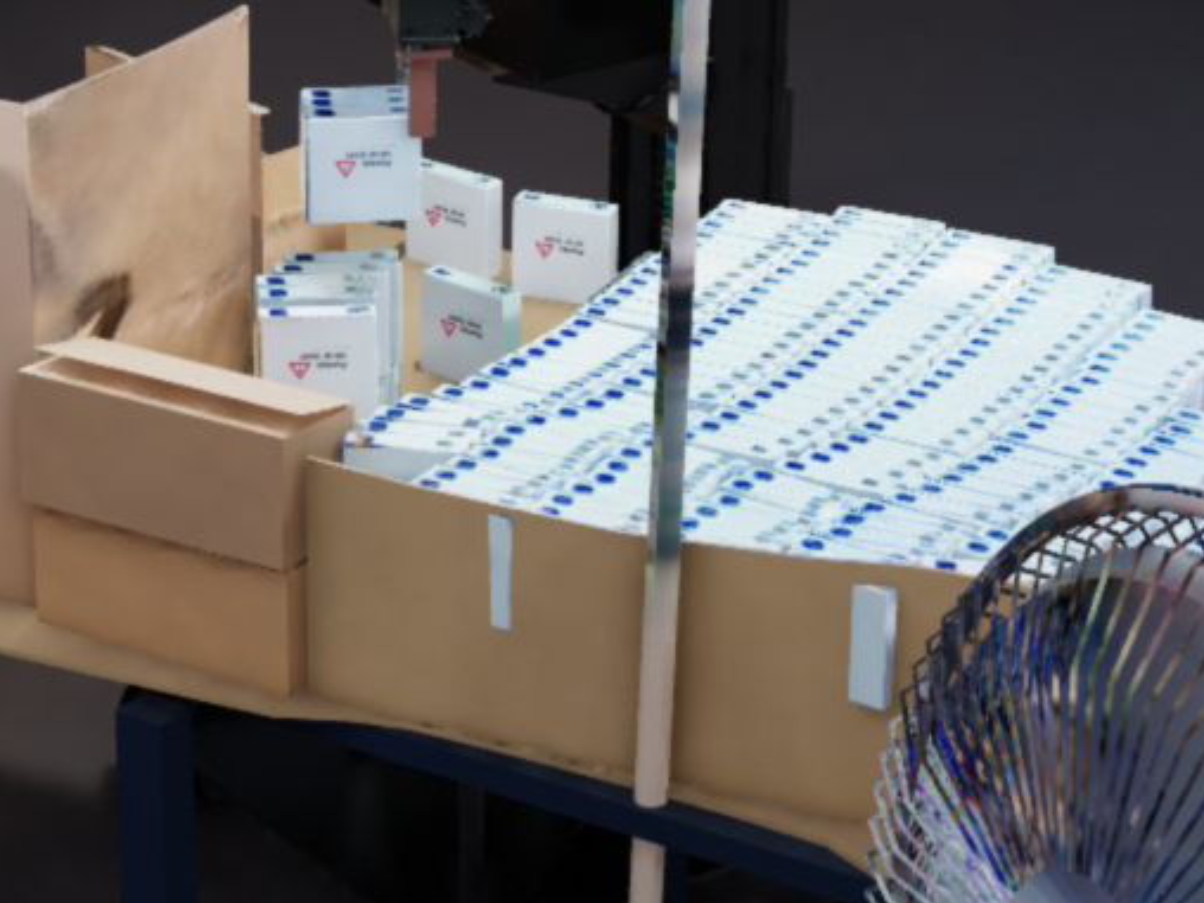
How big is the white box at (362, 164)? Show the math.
Actual size ≈ 8.7 cm
Endpoints: (303, 164), (419, 164)
Size in the image = 419 − 303 = 116 px
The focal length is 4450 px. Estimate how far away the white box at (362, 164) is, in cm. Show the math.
Distance = focal length × actual size ÷ size in the image = 4450 × 8.7 ÷ 116 = 333.8 cm
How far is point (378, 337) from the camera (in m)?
3.310
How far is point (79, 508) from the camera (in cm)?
306.7
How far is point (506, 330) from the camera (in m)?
3.478
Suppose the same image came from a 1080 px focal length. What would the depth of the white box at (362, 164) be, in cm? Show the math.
Distance = focal length × actual size ÷ size in the image = 1080 × 8.7 ÷ 116 = 81.0 cm
